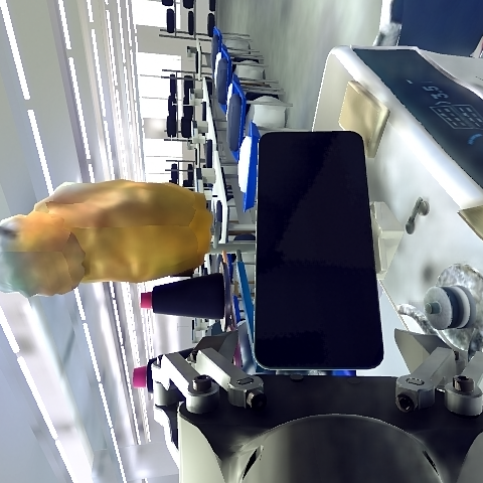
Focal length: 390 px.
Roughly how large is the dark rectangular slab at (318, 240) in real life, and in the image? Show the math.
Actual size ~ 16.0 cm
Opposite edges: (318, 131), (318, 370)
Apparent size = 370 - 131 = 239 px
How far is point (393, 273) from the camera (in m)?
0.257
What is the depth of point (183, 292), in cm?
45.2
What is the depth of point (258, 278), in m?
0.238
